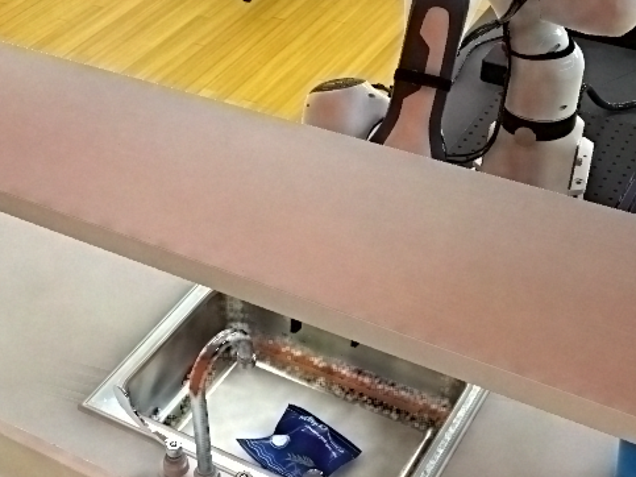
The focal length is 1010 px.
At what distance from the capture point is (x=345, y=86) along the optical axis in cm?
123.5

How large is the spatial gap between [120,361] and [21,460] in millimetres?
255

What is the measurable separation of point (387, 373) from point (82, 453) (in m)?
0.47

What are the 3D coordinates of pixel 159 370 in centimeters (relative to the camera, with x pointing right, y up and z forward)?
(-23.2, -19.4, 145.8)

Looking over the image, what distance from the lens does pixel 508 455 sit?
4.245ft

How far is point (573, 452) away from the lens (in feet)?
4.26

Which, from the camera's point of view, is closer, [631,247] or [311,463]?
[631,247]

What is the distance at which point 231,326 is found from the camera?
1.59 meters

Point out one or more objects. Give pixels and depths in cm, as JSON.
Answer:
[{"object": "faucet spout", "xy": [236, 337], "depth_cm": 112.5}]

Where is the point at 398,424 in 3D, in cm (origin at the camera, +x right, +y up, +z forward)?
(11.8, -27.5, 147.9)

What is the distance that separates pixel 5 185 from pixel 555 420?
796 millimetres

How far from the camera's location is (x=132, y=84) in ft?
3.33

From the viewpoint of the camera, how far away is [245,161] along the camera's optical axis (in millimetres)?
911

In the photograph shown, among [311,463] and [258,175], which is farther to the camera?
[311,463]

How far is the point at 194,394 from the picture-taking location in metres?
1.11

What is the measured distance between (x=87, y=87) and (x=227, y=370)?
0.66 meters

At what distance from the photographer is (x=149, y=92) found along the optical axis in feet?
3.29

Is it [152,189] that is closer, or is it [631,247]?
[631,247]
